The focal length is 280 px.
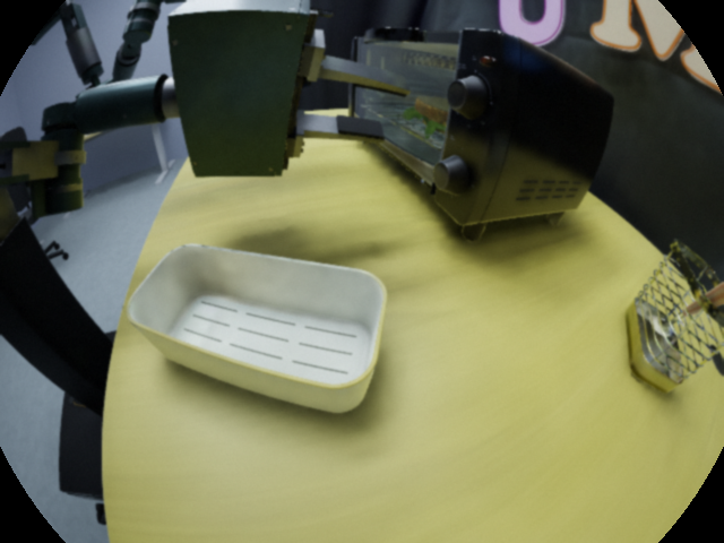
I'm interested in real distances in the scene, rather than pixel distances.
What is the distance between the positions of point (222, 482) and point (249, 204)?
291 mm

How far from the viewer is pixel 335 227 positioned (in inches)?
10.99

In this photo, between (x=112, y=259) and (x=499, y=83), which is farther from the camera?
(x=112, y=259)

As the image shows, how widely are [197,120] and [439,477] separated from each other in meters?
0.276

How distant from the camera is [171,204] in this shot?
1.038 feet

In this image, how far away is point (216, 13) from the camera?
87mm

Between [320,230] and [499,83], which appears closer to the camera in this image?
[499,83]

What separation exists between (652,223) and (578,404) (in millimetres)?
512

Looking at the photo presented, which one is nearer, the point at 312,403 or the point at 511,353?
the point at 312,403

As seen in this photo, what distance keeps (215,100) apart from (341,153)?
0.322 m

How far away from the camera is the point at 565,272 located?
0.248 metres

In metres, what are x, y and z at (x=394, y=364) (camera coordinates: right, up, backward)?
(0.021, -0.060, -0.171)

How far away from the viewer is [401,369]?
0.555 feet

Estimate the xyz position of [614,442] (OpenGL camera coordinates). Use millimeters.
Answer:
(185, -125, -113)

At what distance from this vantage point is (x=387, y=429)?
0.140m

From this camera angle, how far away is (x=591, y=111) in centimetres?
18.7

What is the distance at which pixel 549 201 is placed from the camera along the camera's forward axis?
26.0cm
